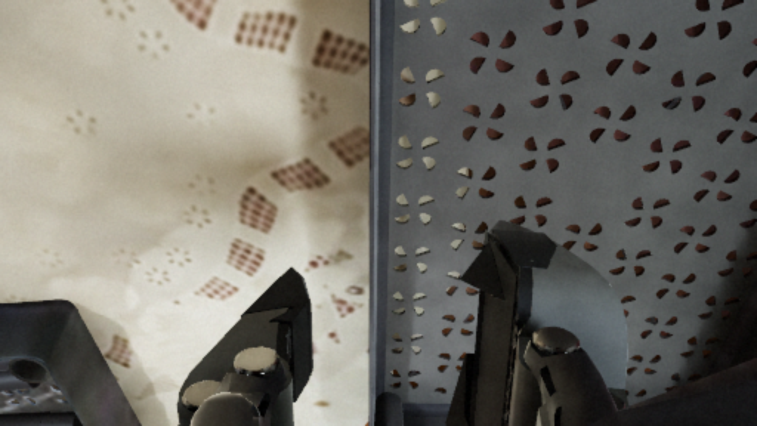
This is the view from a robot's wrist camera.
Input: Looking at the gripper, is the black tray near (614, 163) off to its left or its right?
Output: Right
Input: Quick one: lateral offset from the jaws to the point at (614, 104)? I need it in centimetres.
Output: Right: 7.8 cm
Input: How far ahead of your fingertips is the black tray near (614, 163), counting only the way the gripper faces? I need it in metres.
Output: About 0.073 m
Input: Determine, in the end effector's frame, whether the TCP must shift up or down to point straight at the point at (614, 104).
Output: Up
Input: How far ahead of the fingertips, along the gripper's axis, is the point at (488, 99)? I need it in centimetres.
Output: About 6.6 cm
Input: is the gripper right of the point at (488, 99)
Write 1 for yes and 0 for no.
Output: 0
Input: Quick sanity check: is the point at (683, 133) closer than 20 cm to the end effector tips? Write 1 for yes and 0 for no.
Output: 1
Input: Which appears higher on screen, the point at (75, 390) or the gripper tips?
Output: The gripper tips
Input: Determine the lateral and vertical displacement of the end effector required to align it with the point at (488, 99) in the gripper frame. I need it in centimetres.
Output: Right: 3.6 cm, up: 3.9 cm
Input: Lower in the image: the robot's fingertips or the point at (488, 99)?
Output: The robot's fingertips
